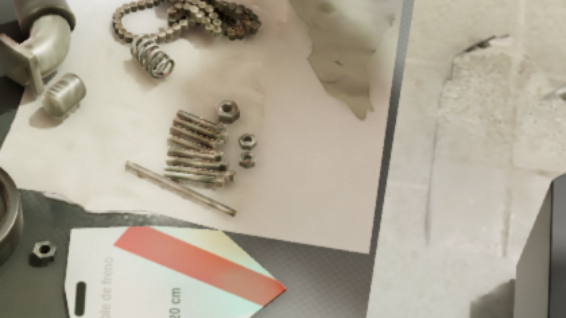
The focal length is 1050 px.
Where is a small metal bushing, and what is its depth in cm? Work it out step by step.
Position in the image: (57, 101)
Endpoints: (46, 111), (81, 79)
Size in pixels = √((81 − 46)² + (111 − 79)²) = 47 px
True size ≈ 3.5 cm
Depth = focal length × true size / size in pixels = 1050 × 3.5 / 47 = 78.2 cm
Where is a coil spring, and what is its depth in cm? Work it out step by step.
Position in the image: (151, 47)
Endpoints: (133, 39), (168, 74)
Size in pixels = √((168 − 133)² + (74 − 39)²) = 49 px
True size ≈ 3.7 cm
Depth = focal length × true size / size in pixels = 1050 × 3.7 / 49 = 79.3 cm
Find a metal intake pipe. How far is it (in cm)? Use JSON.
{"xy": [46, 51], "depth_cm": 76.8}
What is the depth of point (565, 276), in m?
1.38
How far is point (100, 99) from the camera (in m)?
0.78
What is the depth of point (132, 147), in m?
0.75
